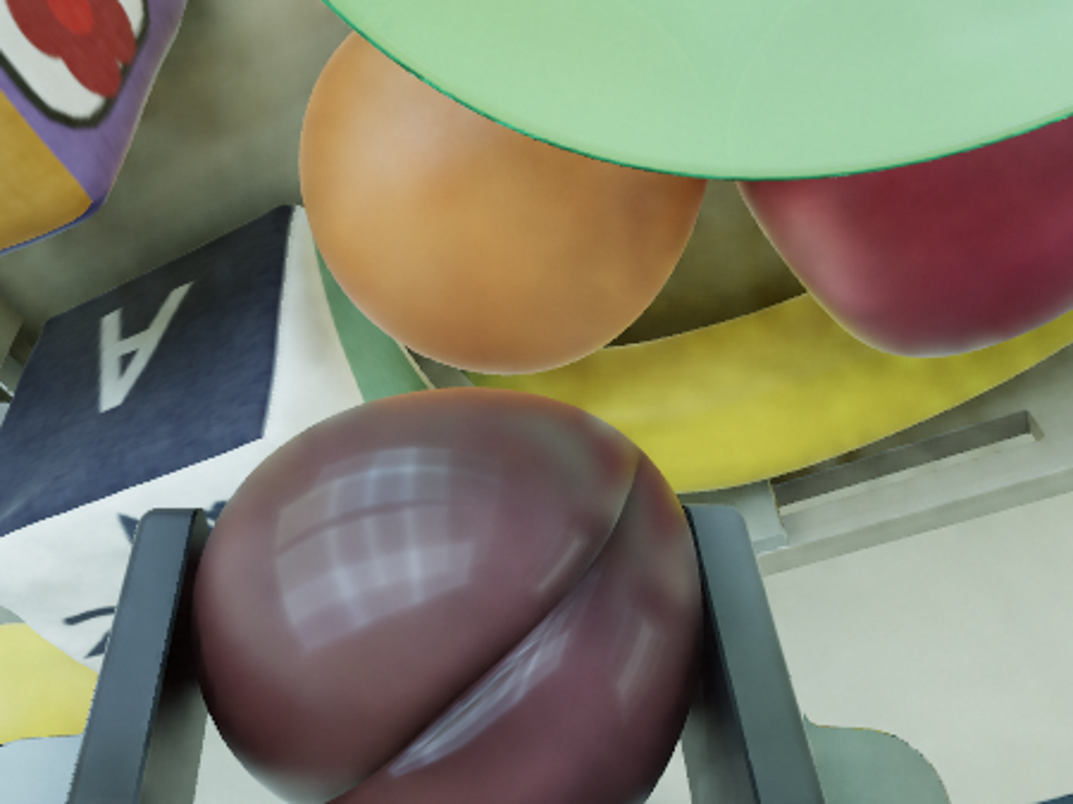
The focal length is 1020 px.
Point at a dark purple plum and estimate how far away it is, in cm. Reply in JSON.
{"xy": [346, 659], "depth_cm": 9.2}
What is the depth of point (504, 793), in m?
0.093
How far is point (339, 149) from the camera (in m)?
0.163
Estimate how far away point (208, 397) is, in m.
0.191
